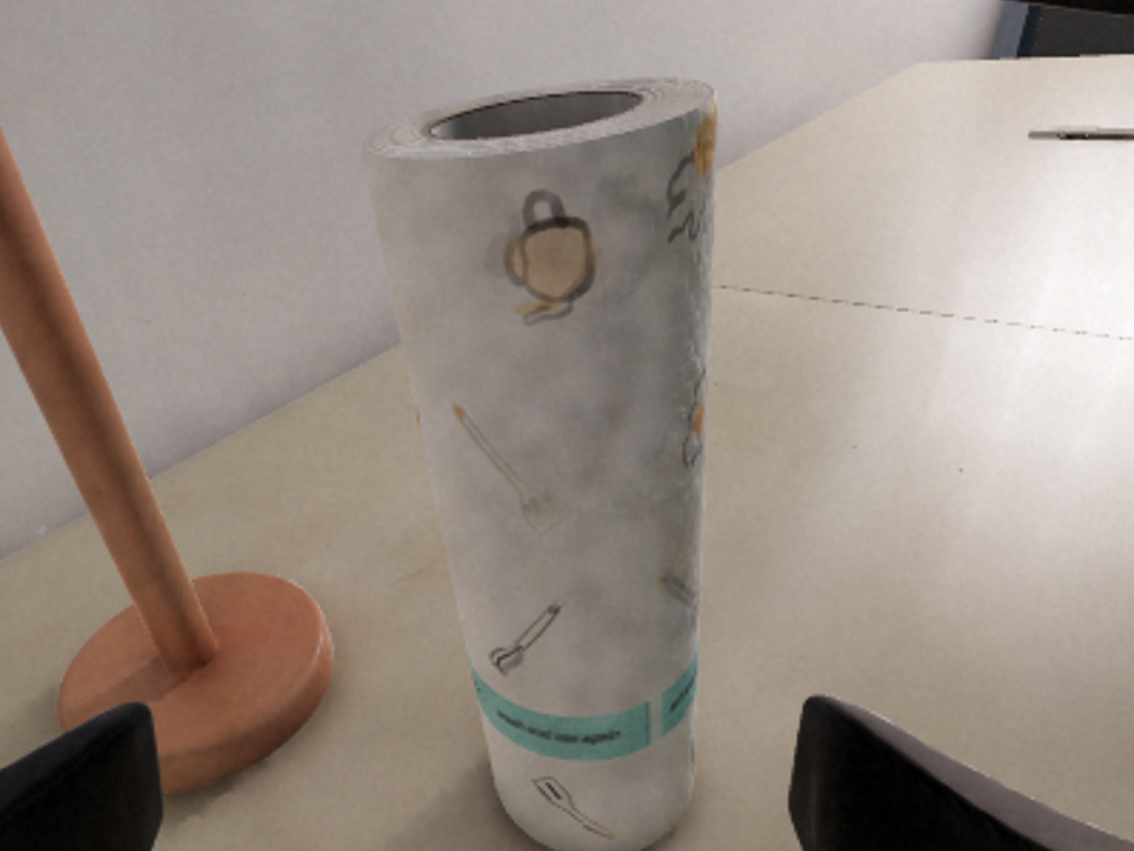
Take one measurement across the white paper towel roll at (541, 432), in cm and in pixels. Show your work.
Real size ≈ 24.4 cm
Edge pixels: (541, 89), (541, 842)
Apparent size = 842 − 89 = 753 px
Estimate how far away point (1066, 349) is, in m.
0.56
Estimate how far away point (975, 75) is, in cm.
141.5
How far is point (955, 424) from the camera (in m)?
0.50
